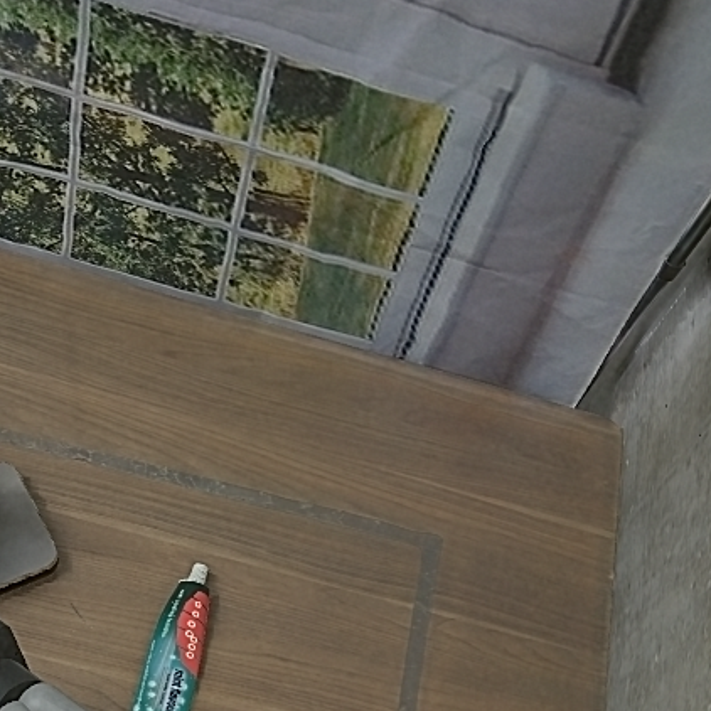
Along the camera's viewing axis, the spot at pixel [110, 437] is 1.5 metres out.
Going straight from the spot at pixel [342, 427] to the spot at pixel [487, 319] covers 0.2 metres.
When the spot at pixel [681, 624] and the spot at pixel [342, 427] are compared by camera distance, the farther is the spot at pixel [342, 427].
